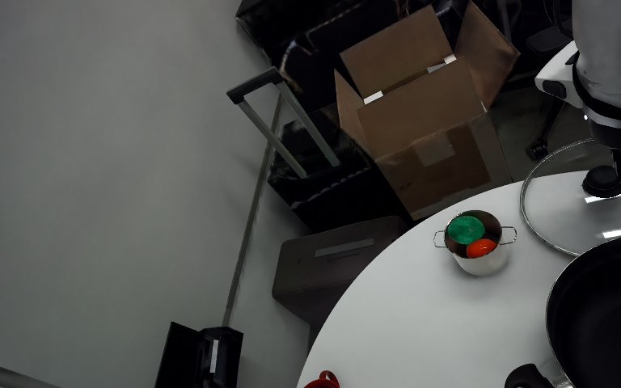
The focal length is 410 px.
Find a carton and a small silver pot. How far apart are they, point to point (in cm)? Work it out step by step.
Carton: pixel (428, 162), depth ≈ 95.4 cm
Small silver pot: pixel (492, 265), depth ≈ 66.0 cm
Offset across the image ≈ 19.0 cm
Depth offset = 95.4 - 66.0 = 29.4 cm
Distance = sqrt(offset across the image^2 + depth offset^2) = sqrt(19.0^2 + 29.4^2) = 35.0 cm
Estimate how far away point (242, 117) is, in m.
1.53
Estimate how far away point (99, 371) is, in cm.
83.1
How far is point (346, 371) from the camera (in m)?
0.71
